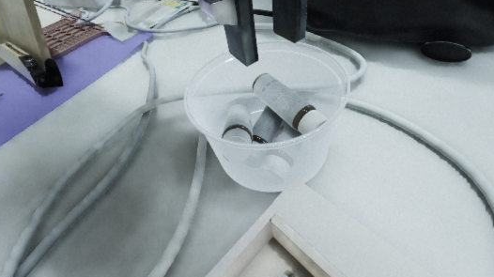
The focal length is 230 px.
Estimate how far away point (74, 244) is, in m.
0.181
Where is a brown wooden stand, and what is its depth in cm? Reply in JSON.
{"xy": [23, 44], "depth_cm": 36.2}
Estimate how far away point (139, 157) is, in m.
0.232
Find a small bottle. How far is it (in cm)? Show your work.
Position in the image: (290, 108)
Endpoints: (278, 114), (296, 93)
Size in pixels = √((296 - 278)² + (114 - 93)²) = 28 px
Real size ≈ 2.3 cm
Depth = focal length × real size / size in pixels = 230 × 2.3 / 28 = 18.9 cm
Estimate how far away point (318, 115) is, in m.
0.173
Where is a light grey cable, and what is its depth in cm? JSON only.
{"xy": [64, 227], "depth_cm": 18.5}
